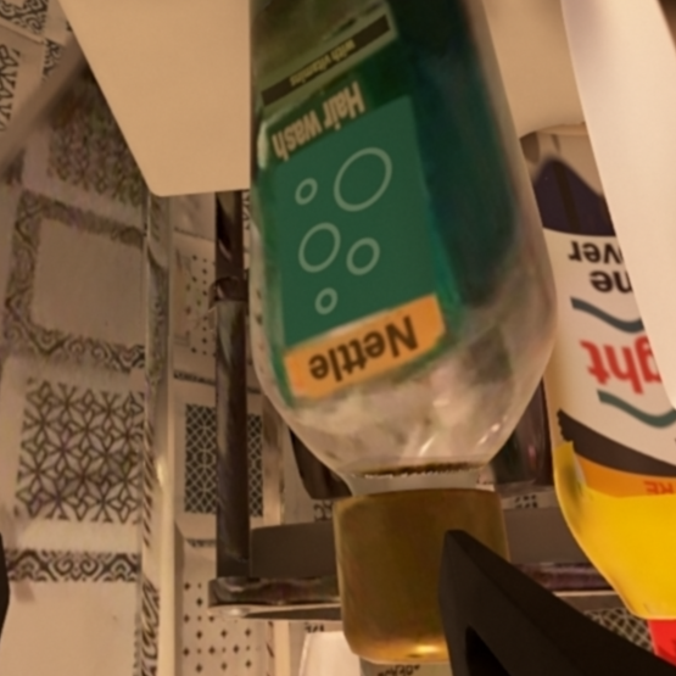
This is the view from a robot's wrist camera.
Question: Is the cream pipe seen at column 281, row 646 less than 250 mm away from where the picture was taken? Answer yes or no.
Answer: no

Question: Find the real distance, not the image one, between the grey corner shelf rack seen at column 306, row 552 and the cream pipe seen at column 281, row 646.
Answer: around 130 mm

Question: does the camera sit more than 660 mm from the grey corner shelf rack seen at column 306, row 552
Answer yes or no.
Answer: no

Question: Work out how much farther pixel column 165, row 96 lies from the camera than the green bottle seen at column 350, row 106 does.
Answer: around 126 mm

